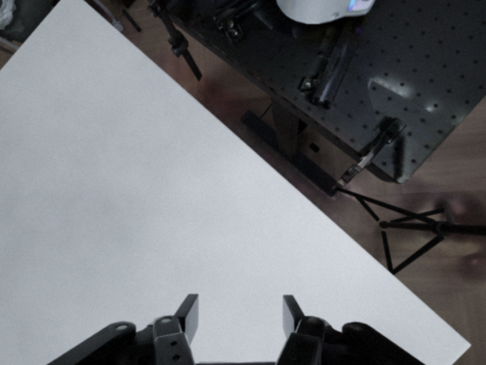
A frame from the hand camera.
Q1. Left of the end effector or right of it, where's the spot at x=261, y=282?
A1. Right

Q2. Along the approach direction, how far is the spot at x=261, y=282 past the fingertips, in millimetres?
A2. 287mm

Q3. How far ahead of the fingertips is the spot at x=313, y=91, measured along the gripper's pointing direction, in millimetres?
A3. 206mm

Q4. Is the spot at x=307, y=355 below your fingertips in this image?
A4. Yes

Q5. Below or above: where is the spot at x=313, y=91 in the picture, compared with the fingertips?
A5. Above

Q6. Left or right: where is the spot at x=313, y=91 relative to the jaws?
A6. Right

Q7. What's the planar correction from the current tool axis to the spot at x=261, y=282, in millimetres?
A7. Right: 32mm / down: 70mm

